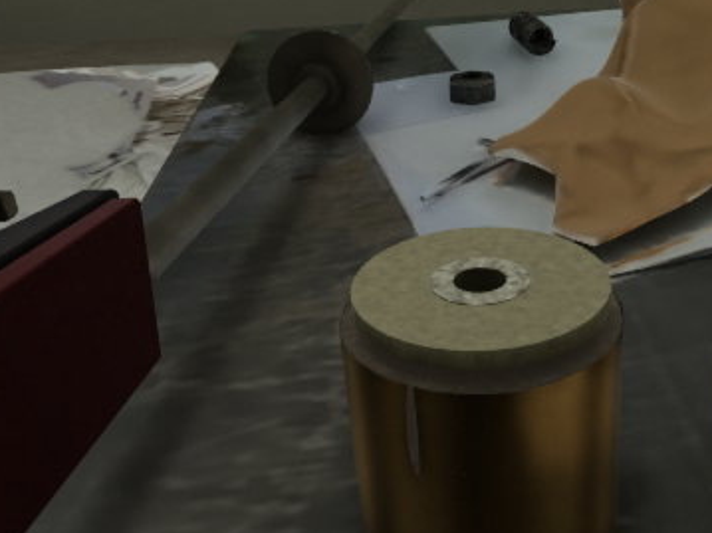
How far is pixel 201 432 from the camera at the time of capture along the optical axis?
0.32 metres

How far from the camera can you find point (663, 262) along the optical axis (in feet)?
1.26

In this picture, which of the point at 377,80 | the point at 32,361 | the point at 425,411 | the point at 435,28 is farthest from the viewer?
the point at 435,28

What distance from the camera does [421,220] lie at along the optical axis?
445mm

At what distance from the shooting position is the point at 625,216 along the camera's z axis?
39.7cm

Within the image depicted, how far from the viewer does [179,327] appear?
38.0cm

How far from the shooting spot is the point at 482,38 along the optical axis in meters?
0.77

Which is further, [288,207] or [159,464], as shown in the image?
[288,207]

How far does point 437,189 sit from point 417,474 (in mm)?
255

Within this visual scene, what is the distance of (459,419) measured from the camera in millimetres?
214

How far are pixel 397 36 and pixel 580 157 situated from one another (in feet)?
1.32

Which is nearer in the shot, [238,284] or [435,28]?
[238,284]

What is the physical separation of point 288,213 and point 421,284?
245mm

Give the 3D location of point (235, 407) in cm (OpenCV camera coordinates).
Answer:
(-4.1, 4.8, 32.6)

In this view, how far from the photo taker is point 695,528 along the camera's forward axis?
250mm

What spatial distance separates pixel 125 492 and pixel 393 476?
100 millimetres

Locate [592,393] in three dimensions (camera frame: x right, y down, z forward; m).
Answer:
(0.057, 0.031, 0.219)
